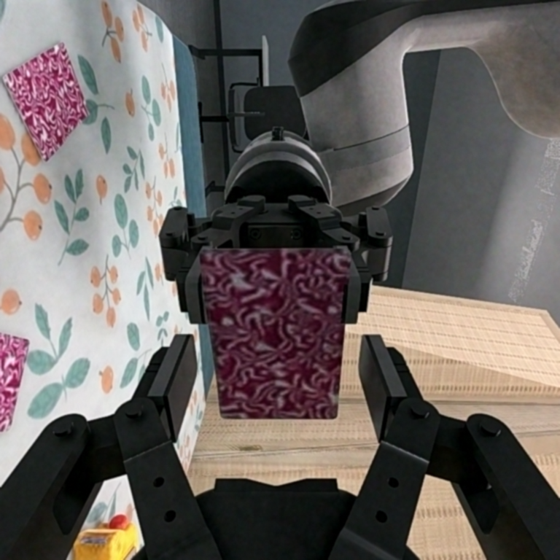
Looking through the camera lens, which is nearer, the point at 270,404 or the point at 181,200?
the point at 270,404

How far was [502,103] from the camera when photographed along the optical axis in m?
0.401

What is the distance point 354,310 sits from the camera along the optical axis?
14.6cm

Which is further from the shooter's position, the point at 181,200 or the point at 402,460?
the point at 181,200

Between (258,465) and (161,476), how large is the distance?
0.701 metres

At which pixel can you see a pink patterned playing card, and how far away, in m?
(49, 109), 0.270 m

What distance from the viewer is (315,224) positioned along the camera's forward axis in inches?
7.72

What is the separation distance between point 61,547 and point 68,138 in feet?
0.977

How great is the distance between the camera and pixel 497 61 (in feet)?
1.186

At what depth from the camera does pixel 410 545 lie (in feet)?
2.211

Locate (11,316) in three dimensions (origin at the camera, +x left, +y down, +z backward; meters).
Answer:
(0.174, 0.024, -0.236)

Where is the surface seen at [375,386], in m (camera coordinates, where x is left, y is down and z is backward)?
(-0.034, 0.038, -0.130)

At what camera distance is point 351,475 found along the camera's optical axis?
0.710 m

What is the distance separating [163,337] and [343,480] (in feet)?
1.498

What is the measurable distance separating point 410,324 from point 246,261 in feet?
3.316

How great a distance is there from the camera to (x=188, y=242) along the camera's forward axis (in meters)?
0.190

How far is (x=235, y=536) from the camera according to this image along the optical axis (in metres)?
0.080
